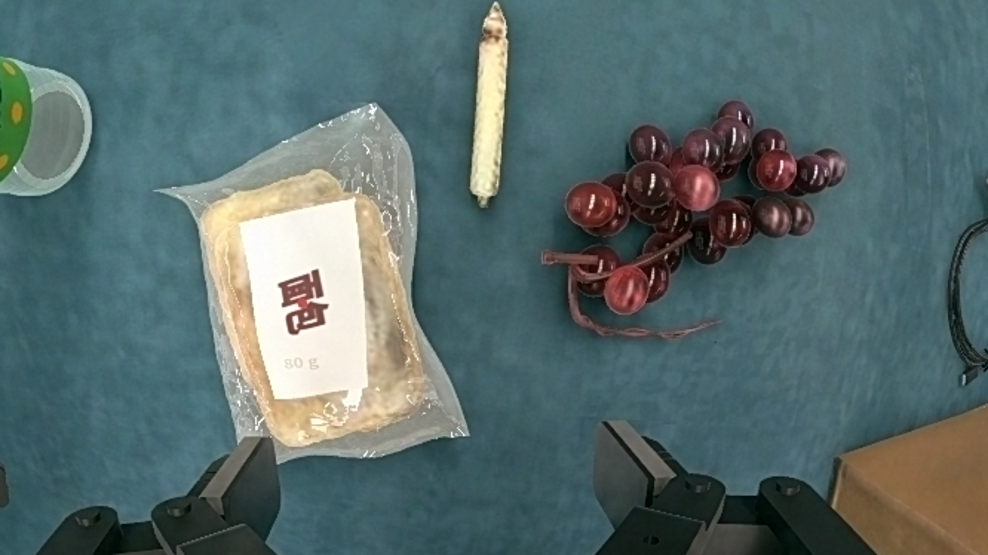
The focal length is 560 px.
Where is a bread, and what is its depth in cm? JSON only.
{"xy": [288, 313], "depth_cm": 21.0}
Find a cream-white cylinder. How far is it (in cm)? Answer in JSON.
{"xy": [491, 73], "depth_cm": 22.5}
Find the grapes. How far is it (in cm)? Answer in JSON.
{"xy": [669, 220], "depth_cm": 23.2}
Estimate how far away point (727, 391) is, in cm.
26.8
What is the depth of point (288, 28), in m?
0.234
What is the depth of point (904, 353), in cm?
26.2
